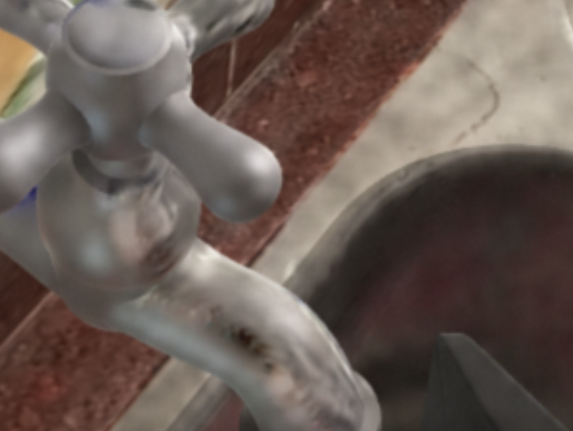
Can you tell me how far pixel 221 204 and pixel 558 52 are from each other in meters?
0.404

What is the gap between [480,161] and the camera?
1.716 feet

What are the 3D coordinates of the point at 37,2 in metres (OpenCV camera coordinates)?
(-0.039, -0.033, 0.194)

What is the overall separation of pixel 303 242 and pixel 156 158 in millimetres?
290

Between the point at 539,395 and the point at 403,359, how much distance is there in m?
0.072

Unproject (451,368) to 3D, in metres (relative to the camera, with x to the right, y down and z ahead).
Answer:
(0.016, 0.015, 0.124)

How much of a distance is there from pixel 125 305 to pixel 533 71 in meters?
0.360

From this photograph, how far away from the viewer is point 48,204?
0.684 feet

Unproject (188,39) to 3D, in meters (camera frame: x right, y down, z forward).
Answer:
(-0.015, -0.027, 0.195)

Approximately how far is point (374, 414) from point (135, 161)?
75 millimetres

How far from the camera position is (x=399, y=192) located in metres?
0.513

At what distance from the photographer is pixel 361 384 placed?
245mm

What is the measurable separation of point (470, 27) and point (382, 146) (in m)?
0.080

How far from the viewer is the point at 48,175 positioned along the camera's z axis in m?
0.211

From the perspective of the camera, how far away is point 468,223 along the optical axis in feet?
1.826

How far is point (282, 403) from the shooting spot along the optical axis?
22.5 centimetres

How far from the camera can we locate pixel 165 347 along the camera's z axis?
0.230 m

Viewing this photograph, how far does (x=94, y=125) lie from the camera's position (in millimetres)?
185

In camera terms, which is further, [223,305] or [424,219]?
[424,219]
